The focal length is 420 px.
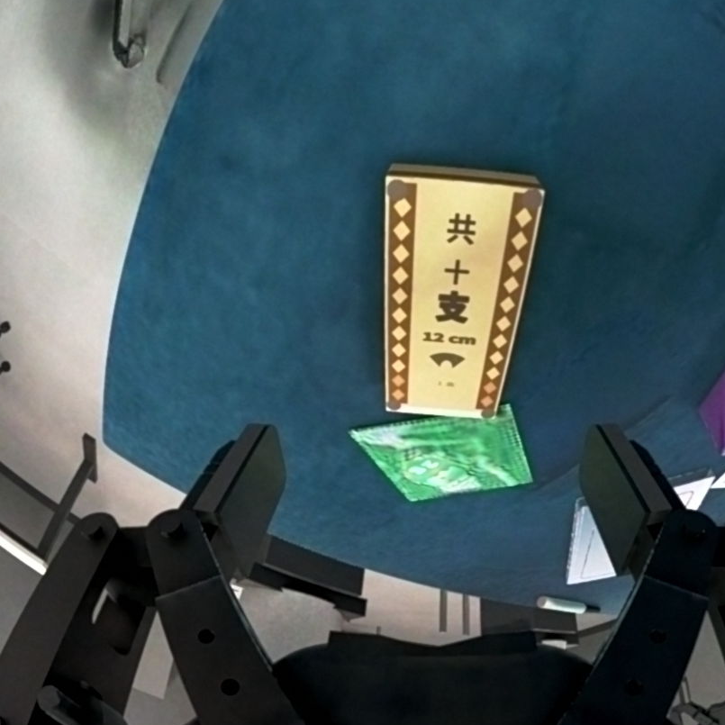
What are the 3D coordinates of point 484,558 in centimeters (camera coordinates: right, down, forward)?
(11.4, 19.9, 37.4)

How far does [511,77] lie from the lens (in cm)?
11.6

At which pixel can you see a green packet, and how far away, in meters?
[470,461], 0.254 meters

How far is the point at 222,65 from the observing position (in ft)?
0.422

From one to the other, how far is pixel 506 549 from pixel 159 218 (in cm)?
38.2

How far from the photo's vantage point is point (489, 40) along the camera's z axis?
4.28 inches

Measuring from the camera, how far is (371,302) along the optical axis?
192 mm

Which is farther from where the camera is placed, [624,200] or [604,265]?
[604,265]

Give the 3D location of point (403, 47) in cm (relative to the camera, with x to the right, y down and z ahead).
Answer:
(1.0, -10.9, 11.6)

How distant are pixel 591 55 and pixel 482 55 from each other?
0.041 m

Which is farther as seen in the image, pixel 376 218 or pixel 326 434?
pixel 326 434

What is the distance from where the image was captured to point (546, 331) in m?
0.186

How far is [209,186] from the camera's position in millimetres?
165

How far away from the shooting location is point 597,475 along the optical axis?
0.304 ft

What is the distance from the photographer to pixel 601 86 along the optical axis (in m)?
0.109

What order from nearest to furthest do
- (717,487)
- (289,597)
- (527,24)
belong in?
(527,24) < (717,487) < (289,597)

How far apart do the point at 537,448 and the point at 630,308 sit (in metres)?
0.113

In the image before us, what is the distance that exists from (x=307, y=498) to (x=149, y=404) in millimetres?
143
